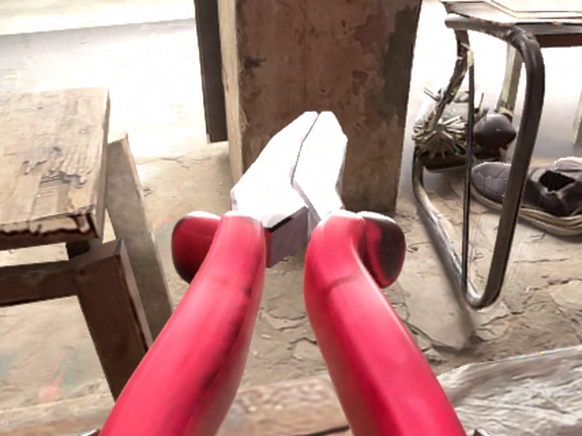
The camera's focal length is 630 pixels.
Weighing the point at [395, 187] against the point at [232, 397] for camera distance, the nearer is the point at [232, 397].
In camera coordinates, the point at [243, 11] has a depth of 103.8 cm.
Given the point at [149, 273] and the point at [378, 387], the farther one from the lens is the point at [149, 273].
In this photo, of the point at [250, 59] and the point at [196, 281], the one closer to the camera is the point at [196, 281].
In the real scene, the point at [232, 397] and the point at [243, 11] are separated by 100.7 cm, point to point.
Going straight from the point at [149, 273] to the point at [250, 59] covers 47.7 cm.
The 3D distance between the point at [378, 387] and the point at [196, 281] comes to 3.9 cm.
